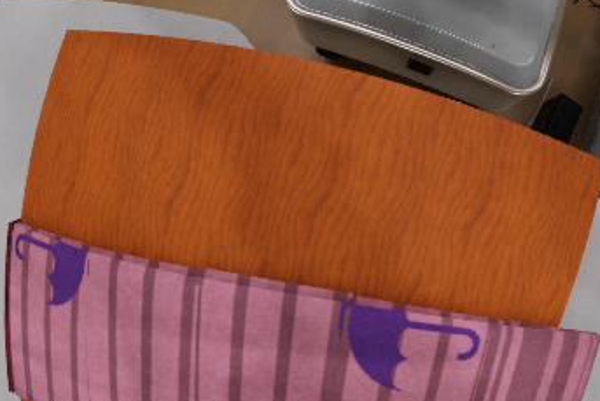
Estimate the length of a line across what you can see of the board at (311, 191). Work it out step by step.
Actual size ≈ 11.7 cm
Edges: (293, 283), (337, 66)
Size in the image = √((337 − 293)² + (283 − 66)²) = 221 px
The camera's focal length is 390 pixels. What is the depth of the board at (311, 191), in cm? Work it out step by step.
Distance = focal length × actual size ÷ size in the image = 390 × 11.7 ÷ 221 = 20.6 cm
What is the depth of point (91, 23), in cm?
28.1
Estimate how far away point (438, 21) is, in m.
0.583
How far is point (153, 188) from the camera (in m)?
0.200
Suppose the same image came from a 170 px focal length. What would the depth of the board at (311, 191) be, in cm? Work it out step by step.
Distance = focal length × actual size ÷ size in the image = 170 × 11.7 ÷ 221 = 9.0 cm
